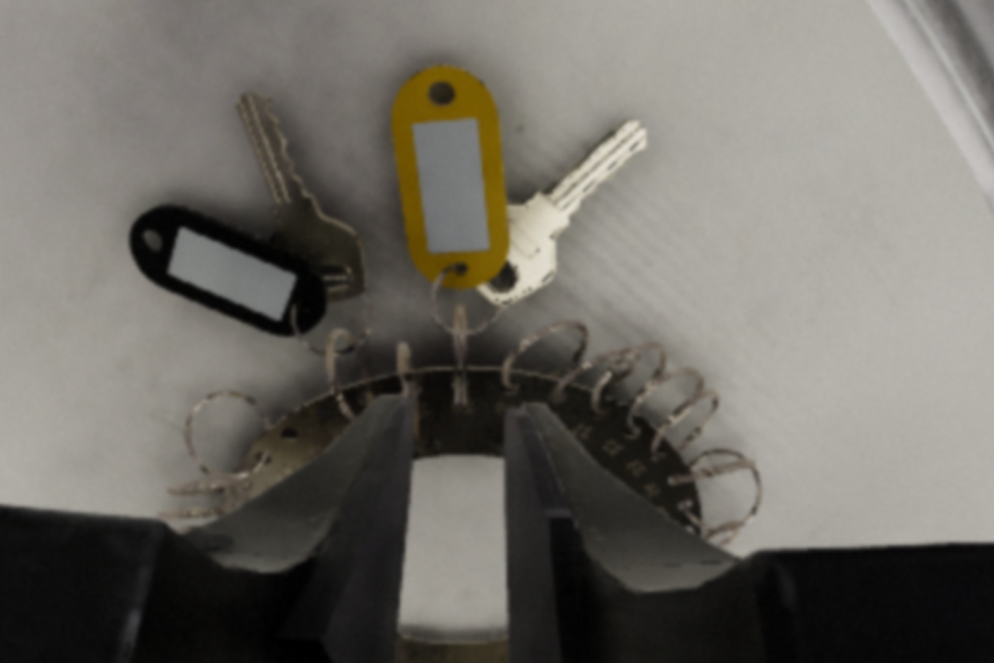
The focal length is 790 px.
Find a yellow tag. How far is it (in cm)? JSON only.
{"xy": [447, 195], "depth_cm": 16.1}
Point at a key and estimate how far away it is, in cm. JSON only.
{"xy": [329, 239], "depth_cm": 16.7}
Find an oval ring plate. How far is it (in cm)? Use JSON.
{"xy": [631, 461], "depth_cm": 19.8}
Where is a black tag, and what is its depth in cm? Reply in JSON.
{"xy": [184, 264], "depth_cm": 17.1}
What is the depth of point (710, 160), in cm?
16.1
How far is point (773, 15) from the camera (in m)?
0.14
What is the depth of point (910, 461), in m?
0.21
